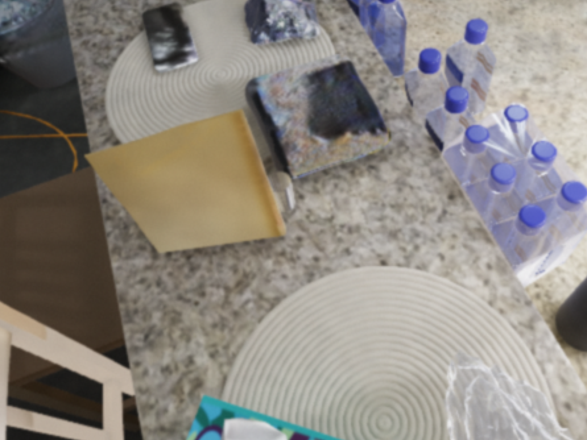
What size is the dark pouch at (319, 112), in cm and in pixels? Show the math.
True size ≈ 15.9 cm
Edge pixels: (261, 132), (371, 96)
Size in pixels = sqrt((371 - 261)^2 + (132 - 96)^2) = 116 px
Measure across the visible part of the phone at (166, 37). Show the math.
True size ≈ 6.8 cm
Edge pixels: (149, 43), (189, 31)
Size in pixels = sqrt((189 - 149)^2 + (43 - 31)^2) = 42 px
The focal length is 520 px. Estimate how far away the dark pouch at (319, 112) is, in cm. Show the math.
Distance = focal length * true size / size in pixels = 520 * 15.9 / 116 = 71.3 cm
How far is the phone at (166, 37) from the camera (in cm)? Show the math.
Distance = focal length * true size / size in pixels = 520 * 6.8 / 42 = 84.2 cm
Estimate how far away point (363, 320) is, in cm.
60.6
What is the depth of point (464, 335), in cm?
58.7
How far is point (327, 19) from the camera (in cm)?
86.9
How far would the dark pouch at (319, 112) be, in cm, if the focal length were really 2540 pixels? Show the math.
Distance = focal length * true size / size in pixels = 2540 * 15.9 / 116 = 348.2 cm
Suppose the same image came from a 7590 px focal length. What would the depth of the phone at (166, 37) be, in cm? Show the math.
Distance = focal length * true size / size in pixels = 7590 * 6.8 / 42 = 1228.9 cm
